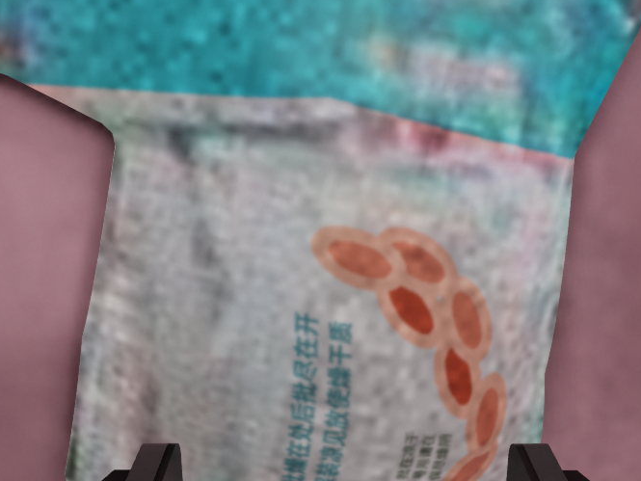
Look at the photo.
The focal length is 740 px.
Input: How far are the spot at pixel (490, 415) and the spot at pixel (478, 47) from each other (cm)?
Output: Approx. 9.3 centimetres.
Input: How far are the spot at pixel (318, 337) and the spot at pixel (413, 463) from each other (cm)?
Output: Approx. 4.3 centimetres.
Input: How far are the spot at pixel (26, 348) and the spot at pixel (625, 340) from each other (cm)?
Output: Approx. 16.9 centimetres.
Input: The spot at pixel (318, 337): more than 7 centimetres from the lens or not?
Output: Yes.
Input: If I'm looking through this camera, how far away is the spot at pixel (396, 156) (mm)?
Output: Approx. 173 millimetres.
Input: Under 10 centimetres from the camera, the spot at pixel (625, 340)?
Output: No.
